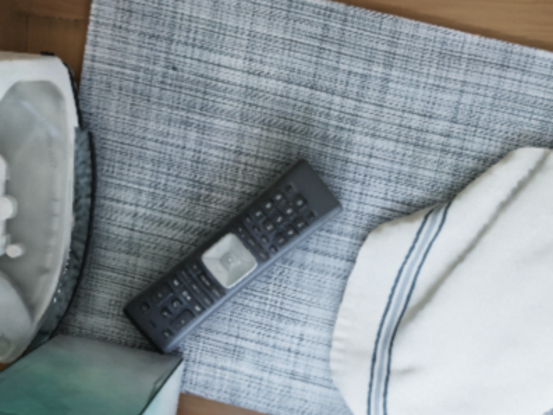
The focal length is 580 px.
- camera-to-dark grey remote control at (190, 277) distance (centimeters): 45.2
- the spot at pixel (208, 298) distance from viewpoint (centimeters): 45.1
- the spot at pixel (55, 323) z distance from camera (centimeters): 48.0
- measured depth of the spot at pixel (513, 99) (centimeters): 43.6
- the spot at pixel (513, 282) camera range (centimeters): 43.8
